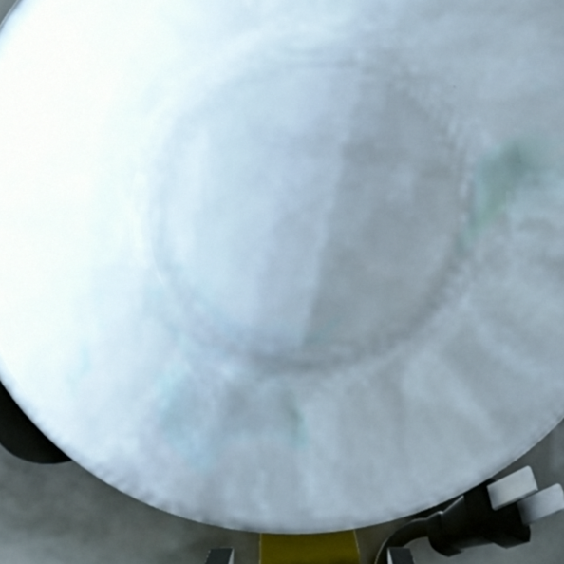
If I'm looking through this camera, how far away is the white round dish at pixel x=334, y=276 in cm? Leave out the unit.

12.2

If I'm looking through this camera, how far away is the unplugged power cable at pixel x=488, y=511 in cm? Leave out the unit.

13.3

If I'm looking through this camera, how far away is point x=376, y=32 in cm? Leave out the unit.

9.2

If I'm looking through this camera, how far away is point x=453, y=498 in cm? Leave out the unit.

16.2

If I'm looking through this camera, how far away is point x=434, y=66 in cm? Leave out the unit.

9.6

